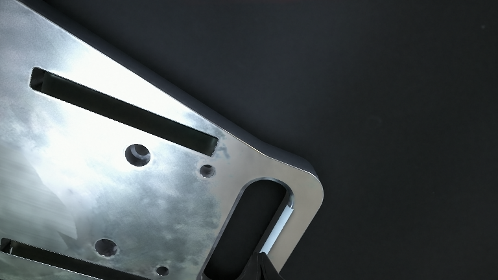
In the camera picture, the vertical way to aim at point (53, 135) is up.
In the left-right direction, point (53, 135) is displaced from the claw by 0.11 meters to the left.
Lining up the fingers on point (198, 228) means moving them 0.04 meters to the left and 0.01 meters up.
